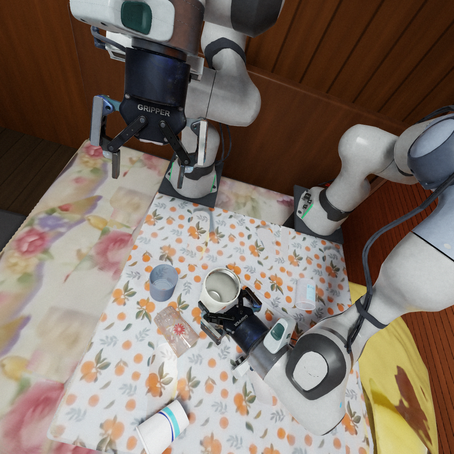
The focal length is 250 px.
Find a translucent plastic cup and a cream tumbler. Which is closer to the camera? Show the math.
Translucent plastic cup: at (305, 288), depth: about 73.8 cm
Cream tumbler: at (226, 285), depth: about 65.4 cm
Comparison: 65.4 < 73.8
Closer: cream tumbler
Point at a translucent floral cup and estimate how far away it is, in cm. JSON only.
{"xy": [176, 339], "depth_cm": 56.8}
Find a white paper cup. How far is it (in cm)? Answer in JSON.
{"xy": [165, 430], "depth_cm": 47.7}
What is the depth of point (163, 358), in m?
0.592
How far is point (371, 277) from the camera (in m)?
1.357
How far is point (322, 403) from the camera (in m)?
0.426
